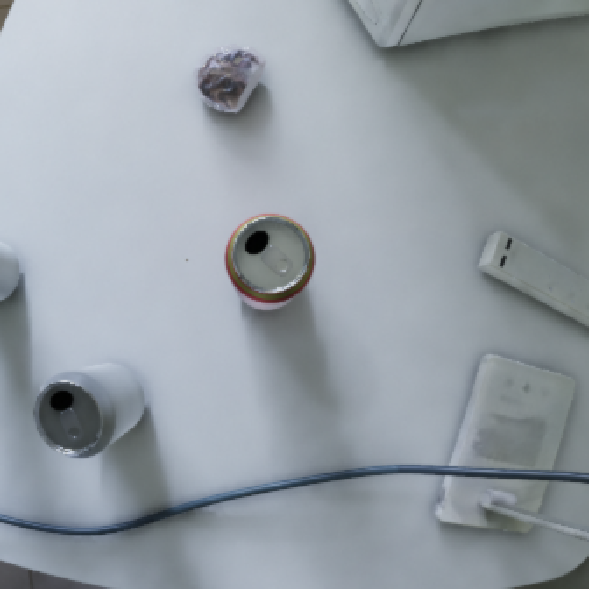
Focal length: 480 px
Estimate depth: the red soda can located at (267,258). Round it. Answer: Somewhere near 13 inches.
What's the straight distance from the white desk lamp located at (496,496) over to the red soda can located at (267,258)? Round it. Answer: They're about 13 inches apart.
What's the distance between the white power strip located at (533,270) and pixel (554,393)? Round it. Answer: Around 5 inches.
